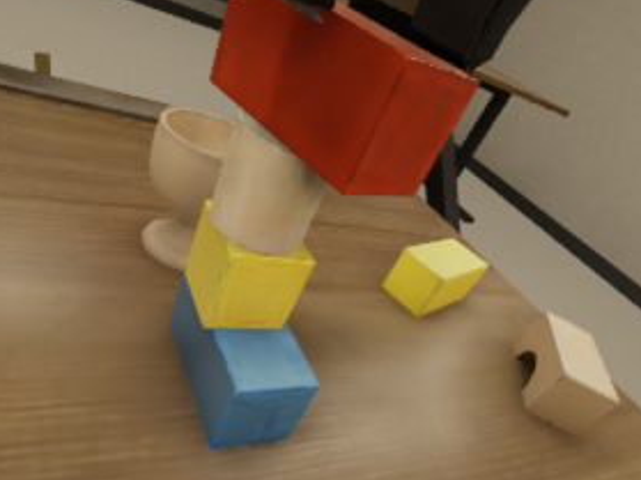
The distance from the camera to the natural wood cylinder at <279, 214> is 5 inches.
The distance from the camera to the blue block at <279, 389> is 5 inches.
The distance from the camera to the yellow cube at <235, 285> is 5 inches.
The distance from the camera to the red block at <354, 81> is 4 inches.
The distance from the camera to the natural wood arch block at <573, 396> is 9 inches.
